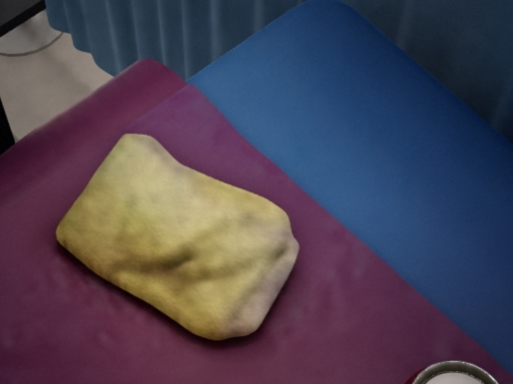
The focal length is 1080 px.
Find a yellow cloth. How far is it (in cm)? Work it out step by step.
Pixel: (187, 228)
Edges: (90, 180), (277, 295)
Apparent size = sqrt((277 - 90)^2 + (295 - 180)^2) = 220 px
Actual size ≈ 15.7 cm
Distance = focal length * actual size / apparent size = 1080 * 15.7 / 220 = 77.1 cm
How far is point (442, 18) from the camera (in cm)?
86.1
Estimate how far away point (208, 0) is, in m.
1.21
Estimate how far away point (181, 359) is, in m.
0.74
